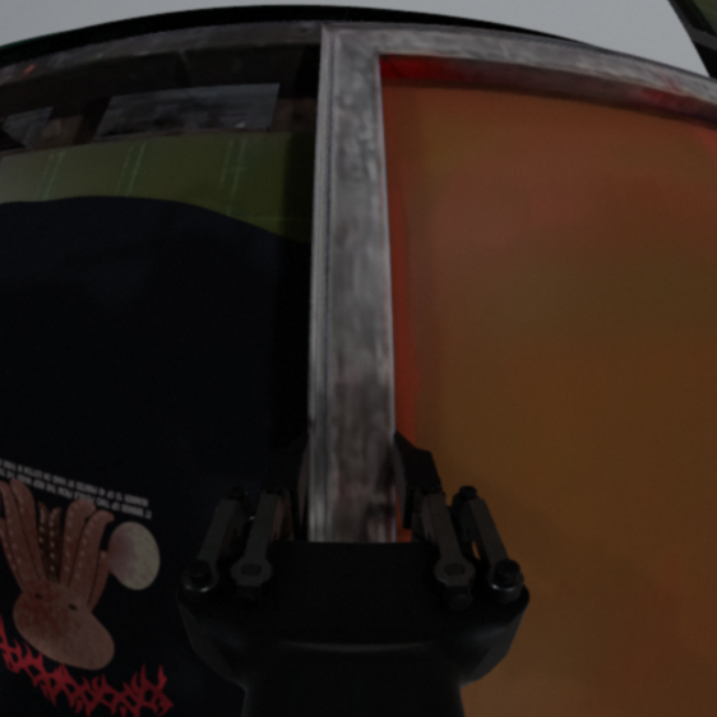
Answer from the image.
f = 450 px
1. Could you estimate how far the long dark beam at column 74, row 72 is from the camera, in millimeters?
Depth: 341 mm.
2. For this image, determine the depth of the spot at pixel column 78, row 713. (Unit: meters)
The depth is 0.248 m.
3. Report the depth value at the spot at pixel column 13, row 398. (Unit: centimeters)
30.1 cm from the camera.
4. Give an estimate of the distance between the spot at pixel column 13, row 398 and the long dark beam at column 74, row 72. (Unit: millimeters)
Best guess: 341 mm.
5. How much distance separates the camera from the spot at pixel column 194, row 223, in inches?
Depth: 13.1 in.
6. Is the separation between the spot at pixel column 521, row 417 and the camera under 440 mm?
yes
